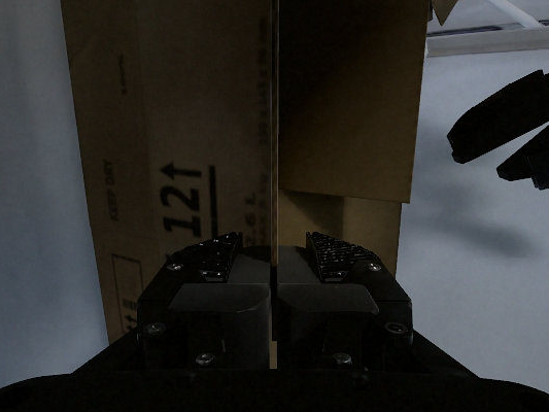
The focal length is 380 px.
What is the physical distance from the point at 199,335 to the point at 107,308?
0.27 m

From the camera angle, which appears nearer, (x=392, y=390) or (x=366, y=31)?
(x=392, y=390)

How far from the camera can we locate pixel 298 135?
0.656ft

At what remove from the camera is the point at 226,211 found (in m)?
0.23

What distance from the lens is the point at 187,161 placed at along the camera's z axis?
0.24 meters

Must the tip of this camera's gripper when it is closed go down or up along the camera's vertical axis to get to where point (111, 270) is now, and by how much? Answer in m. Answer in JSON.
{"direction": "down", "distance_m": 0.028}

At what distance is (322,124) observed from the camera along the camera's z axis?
19.2cm

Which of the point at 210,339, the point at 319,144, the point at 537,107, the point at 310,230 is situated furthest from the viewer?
the point at 537,107

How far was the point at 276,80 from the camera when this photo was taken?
0.13m

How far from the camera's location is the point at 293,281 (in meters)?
0.12

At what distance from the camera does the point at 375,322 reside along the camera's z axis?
96mm

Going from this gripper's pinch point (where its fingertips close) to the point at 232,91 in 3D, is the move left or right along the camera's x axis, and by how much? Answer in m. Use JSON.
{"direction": "left", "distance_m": 0.023}

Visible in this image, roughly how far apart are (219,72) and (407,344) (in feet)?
0.57

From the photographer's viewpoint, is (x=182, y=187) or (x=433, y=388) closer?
(x=433, y=388)

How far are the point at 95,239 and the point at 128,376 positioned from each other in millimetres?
280

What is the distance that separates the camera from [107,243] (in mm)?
297

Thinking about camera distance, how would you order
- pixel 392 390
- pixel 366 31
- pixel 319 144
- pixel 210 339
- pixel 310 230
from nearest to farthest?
pixel 392 390 → pixel 210 339 → pixel 366 31 → pixel 319 144 → pixel 310 230

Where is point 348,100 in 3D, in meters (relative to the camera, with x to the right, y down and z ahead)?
(0.036, -0.051, 0.184)

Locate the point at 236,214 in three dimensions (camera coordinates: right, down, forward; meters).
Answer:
(-0.023, 0.005, 0.227)

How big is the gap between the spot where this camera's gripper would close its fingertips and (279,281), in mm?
62

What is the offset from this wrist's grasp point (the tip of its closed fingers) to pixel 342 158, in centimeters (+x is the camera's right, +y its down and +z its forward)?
(3.5, -4.8, 1.0)

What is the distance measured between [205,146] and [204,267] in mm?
111

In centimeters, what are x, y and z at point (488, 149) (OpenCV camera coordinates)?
(15.6, -4.1, 27.5)

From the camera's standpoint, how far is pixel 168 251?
0.26m

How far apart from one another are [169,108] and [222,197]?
0.210 ft

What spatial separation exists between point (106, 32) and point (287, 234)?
175 millimetres

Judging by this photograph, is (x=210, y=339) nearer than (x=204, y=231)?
Yes
